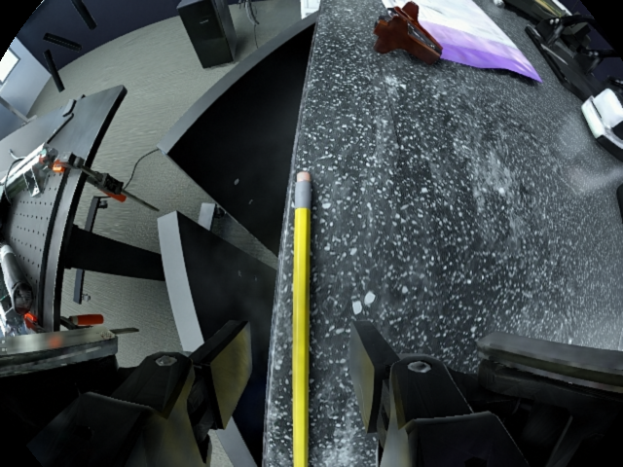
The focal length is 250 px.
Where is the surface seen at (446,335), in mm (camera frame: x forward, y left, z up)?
(104, -68, -51)

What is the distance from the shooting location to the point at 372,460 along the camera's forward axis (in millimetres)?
88

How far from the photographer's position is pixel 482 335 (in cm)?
10.2

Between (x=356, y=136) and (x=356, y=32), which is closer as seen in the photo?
(x=356, y=136)

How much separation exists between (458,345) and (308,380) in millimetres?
78

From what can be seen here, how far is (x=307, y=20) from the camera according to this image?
218mm

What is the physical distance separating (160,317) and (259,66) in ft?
3.65

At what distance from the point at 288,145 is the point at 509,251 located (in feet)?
1.14

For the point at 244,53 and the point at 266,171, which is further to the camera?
the point at 244,53

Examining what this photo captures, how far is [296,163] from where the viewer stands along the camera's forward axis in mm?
126

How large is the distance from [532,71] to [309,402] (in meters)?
0.35

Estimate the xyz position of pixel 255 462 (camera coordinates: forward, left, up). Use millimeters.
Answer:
(119, 40, -166)

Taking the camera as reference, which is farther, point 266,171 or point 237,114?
point 266,171

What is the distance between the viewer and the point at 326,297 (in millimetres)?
110

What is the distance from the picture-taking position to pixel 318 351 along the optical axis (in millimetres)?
104

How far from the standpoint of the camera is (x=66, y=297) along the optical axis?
37.14 inches

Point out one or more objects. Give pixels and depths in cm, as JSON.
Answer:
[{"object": "yellow pencil", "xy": [303, 234], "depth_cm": 11.0}, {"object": "staple remover", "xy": [397, 28], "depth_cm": 12.1}]

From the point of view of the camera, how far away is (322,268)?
11.3cm
